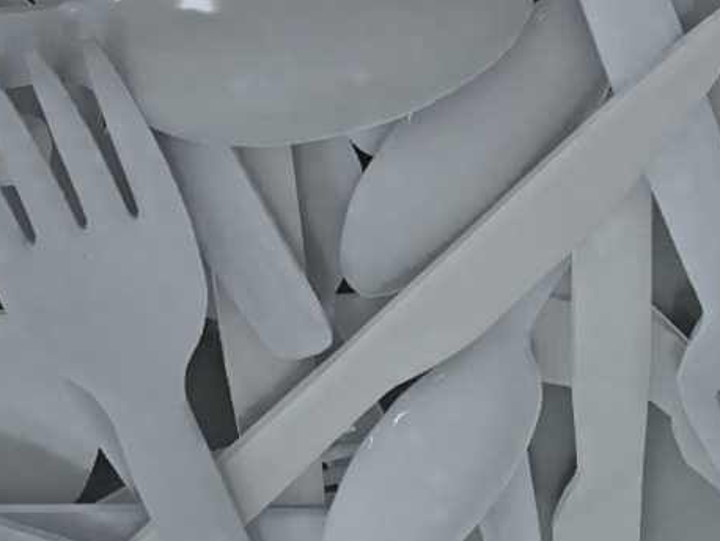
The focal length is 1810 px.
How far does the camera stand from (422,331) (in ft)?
0.820

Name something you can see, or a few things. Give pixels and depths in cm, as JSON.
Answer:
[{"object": "white plastic knife", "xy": [543, 208], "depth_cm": 24.0}]

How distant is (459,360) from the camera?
265mm

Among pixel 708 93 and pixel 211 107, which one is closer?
pixel 211 107

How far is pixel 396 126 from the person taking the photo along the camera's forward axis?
0.755 ft

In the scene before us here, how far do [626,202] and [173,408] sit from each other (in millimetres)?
69

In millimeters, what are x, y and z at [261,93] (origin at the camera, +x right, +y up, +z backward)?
(-11, 20, -209)

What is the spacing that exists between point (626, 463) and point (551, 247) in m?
0.074

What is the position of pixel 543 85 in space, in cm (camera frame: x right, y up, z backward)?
(2.4, 2.4, -23.1)

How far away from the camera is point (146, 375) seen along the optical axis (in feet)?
0.776

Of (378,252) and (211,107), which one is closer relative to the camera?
(211,107)

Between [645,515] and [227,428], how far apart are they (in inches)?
3.72

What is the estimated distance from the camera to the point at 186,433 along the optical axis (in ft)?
0.797

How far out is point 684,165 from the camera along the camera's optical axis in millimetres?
244

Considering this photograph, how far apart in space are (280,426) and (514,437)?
0.042 metres

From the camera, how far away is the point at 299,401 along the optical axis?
0.826 feet

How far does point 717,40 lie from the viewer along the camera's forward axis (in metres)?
0.228
